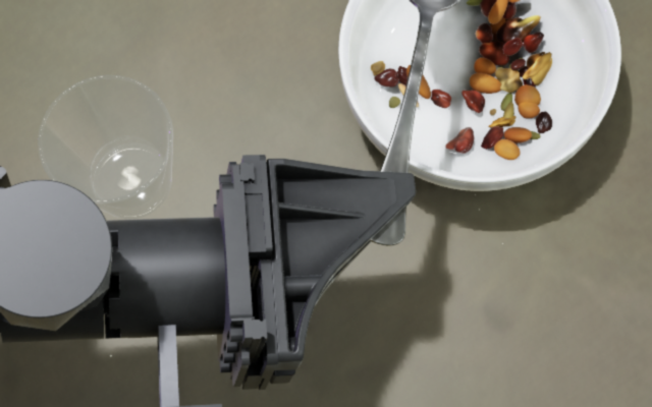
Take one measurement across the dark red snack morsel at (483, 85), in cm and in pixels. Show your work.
Actual size ≈ 3.4 cm
Opposite edges: (472, 110), (494, 63)
Size in the image = √((494 − 472)² + (110 − 63)²) = 52 px
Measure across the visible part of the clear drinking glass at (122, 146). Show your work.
Actual size ≈ 8.0 cm
Opposite edges: (51, 103), (172, 177)
Size in the image = √((172 − 51)² + (177 − 103)²) = 142 px
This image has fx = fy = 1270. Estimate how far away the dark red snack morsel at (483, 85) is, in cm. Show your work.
Distance = focal length × actual size ÷ size in the image = 1270 × 3.4 ÷ 52 = 83.0 cm
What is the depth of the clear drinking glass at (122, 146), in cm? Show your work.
Distance = focal length × actual size ÷ size in the image = 1270 × 8.0 ÷ 142 = 71.5 cm
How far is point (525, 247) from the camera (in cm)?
77.0
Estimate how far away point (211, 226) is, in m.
0.60
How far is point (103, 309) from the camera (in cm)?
58.3
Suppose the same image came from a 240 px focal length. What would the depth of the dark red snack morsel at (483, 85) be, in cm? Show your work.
Distance = focal length × actual size ÷ size in the image = 240 × 3.4 ÷ 52 = 15.7 cm
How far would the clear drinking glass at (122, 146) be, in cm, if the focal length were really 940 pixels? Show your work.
Distance = focal length × actual size ÷ size in the image = 940 × 8.0 ÷ 142 = 53.0 cm
